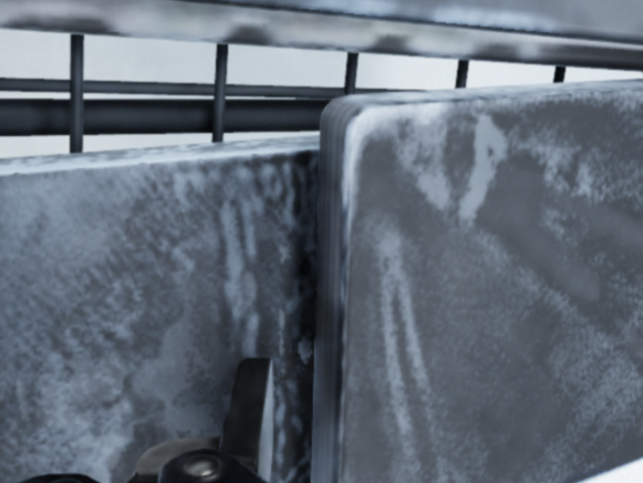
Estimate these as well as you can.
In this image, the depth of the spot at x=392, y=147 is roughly 0.132 meters.
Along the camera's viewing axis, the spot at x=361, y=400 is 0.146 meters out.
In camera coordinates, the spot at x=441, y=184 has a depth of 0.140 meters.
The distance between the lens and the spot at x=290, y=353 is 0.160 meters.
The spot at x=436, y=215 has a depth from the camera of 0.142 meters.
